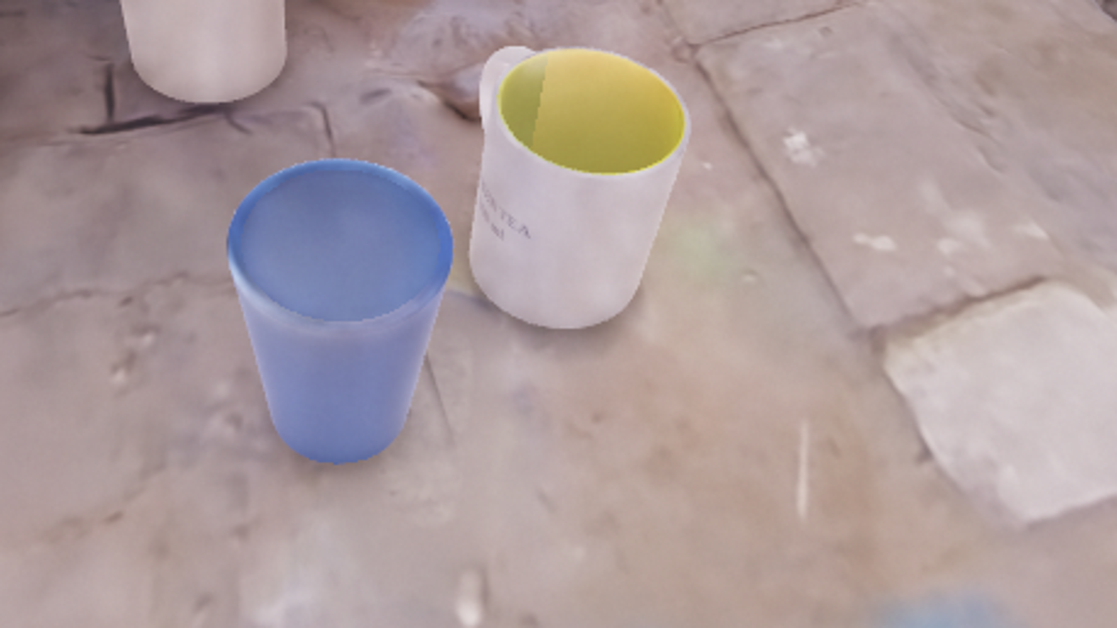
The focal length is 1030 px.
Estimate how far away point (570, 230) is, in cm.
41.7
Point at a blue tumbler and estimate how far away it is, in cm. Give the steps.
Pixel: (315, 273)
Edge pixels: (248, 335), (447, 280)
Size in pixels = sqrt((447 - 248)**2 + (335 - 280)**2) = 206 px
Physical size ~ 7.2 cm
Depth = focal length * physical size / size in pixels = 1030 * 7.2 / 206 = 36.0 cm
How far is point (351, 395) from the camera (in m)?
0.36
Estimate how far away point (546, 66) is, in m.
0.44
